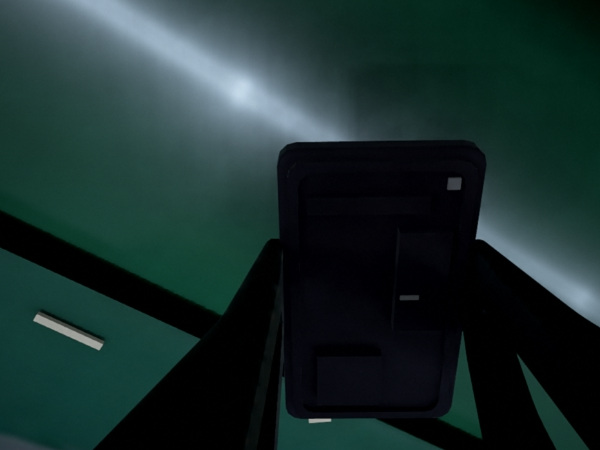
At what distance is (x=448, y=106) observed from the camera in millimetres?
147

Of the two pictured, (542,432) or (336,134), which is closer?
(542,432)

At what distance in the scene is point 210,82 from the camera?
0.142 meters

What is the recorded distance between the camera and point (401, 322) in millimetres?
117

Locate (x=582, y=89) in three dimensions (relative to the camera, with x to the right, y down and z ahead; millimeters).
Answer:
(74, -35, 145)

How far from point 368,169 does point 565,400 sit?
0.162 ft

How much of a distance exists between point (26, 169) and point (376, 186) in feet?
0.335

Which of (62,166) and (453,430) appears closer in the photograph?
(62,166)

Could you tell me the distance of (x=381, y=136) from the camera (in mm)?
151

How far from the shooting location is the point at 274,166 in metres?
0.154

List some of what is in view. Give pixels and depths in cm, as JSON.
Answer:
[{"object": "loose stick", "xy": [66, 330], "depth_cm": 16.3}]

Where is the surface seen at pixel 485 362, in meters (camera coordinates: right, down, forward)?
(0.036, 0.026, 0.107)

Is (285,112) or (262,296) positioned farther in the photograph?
(285,112)

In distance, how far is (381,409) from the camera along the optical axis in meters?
0.131

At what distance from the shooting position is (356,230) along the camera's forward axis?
0.110 m

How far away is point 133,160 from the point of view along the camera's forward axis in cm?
15.3

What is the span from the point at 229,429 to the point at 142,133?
105 mm

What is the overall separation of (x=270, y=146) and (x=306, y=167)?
51 mm
